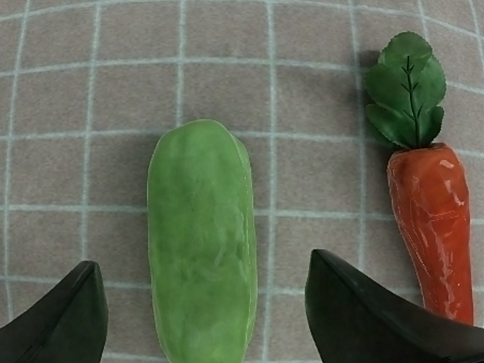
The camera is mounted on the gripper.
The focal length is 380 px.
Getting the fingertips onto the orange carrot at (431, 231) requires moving 106 mm to the right, 1 mm up and 31 mm forward.
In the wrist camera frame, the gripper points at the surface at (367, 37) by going up.
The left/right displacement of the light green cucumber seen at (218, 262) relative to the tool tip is 6 mm to the right.
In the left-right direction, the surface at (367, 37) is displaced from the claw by 94 mm to the right.
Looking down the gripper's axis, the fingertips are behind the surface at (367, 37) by 103 mm.
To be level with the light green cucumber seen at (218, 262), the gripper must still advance 21 mm.
